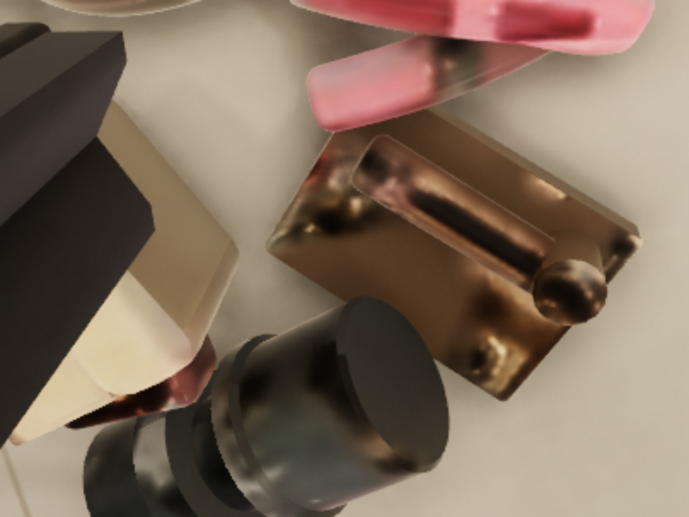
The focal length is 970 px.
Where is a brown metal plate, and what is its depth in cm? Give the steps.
Position in the image: (394, 220)
Endpoints: (318, 157), (582, 322)
Apparent size = sqrt((582 - 318)^2 + (322 - 157)^2) = 311 px
True size: about 5.1 cm
Depth = focal length * true size / apparent size = 970 * 5.1 / 311 = 15.9 cm
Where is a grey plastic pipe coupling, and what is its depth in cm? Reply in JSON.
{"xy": [167, 473], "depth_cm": 16.0}
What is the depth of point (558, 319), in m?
0.156
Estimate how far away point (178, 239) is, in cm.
15.2
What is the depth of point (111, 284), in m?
0.092
